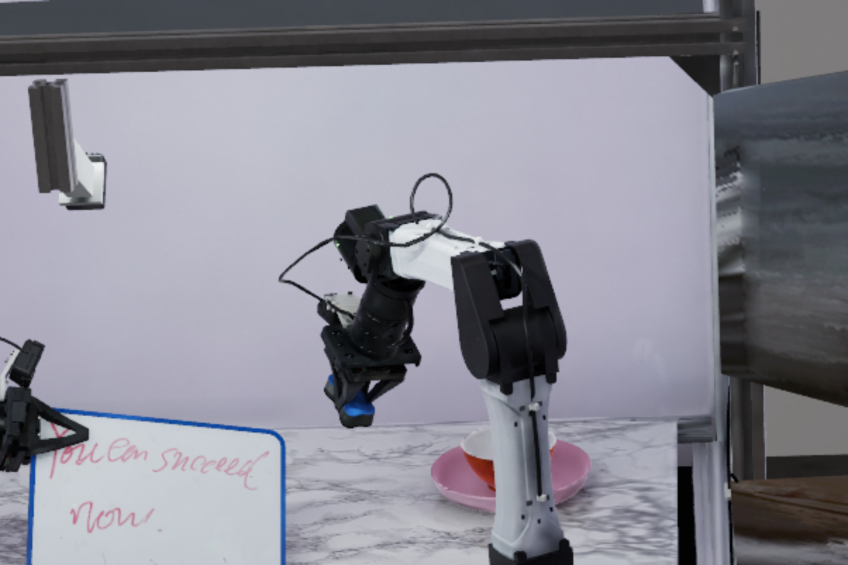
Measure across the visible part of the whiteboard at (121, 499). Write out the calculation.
Actual size ~ 29.8 cm
Edges: (29, 492), (285, 514)
Apparent size = sqrt((285 - 29)**2 + (514 - 492)**2) = 257 px
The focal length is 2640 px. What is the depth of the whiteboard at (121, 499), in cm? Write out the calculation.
Depth = focal length * actual size / apparent size = 2640 * 29.8 / 257 = 306.1 cm
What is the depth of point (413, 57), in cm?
227.3
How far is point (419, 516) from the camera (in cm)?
322.3
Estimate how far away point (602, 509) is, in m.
3.210
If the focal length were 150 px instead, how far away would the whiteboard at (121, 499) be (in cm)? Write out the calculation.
Depth = focal length * actual size / apparent size = 150 * 29.8 / 257 = 17.4 cm
